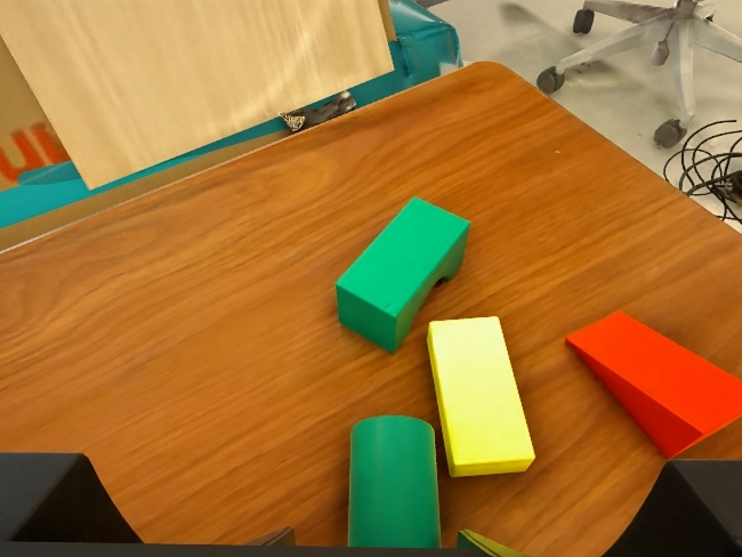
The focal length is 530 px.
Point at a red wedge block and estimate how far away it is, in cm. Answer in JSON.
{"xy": [663, 371], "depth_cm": 19.8}
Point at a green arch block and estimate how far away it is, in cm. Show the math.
Location: (433, 242)
Opposite edges: (354, 330), (446, 211)
Size in the image = sqrt((446 - 354)**2 + (330 - 211)**2) = 150 px
True size ~ 6.5 cm
Distance = focal length * true size / size in the image = 530 * 6.5 / 150 = 23.0 cm
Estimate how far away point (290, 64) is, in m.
0.34
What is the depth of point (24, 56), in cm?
27.9
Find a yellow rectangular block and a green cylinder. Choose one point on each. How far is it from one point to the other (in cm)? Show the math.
Yellow rectangular block: at (481, 360), depth ~ 20.4 cm
Green cylinder: at (377, 506), depth ~ 16.1 cm
Difference across the image ~ 5.9 cm
Depth difference = 20.4 - 16.1 = 4.3 cm
Straight-line distance = sqrt(difference across the image**2 + depth difference**2) = sqrt(5.9**2 + 4.3**2) = 7.3 cm
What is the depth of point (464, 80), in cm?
33.0
